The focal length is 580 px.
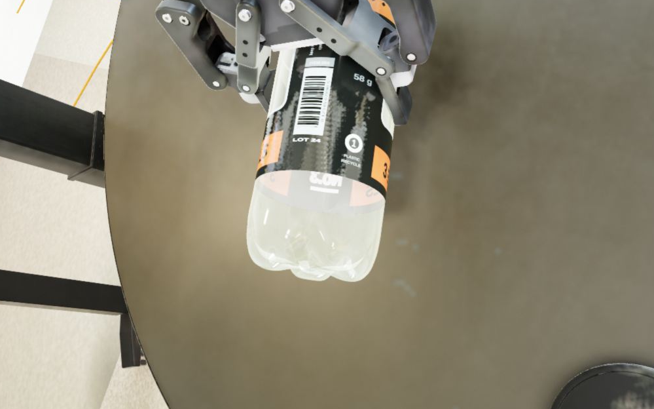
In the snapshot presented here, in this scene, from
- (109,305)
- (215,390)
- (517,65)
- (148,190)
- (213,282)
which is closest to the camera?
(517,65)

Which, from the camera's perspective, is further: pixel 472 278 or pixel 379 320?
pixel 379 320

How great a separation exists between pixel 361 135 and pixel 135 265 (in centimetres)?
35.1

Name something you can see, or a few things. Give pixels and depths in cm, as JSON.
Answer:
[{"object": "tennis ball can", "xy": [325, 227], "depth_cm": 28.6}]

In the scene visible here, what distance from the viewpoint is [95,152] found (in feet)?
2.372

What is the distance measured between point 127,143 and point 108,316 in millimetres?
1479

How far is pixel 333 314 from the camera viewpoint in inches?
15.90

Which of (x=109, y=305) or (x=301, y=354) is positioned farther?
(x=109, y=305)

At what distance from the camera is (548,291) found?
31.5cm

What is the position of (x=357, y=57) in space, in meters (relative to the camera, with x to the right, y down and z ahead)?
(0.016, -0.075, 0.294)

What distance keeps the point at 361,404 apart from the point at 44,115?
20.79 inches

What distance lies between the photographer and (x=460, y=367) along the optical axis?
1.106 feet

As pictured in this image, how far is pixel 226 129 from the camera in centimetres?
52.8

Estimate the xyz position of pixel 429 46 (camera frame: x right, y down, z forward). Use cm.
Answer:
(5.0, -7.7, 28.3)

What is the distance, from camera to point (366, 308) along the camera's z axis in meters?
0.387

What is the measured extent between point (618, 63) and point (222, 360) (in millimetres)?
347

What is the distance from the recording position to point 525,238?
33.0 centimetres

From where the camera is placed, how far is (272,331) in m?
0.437
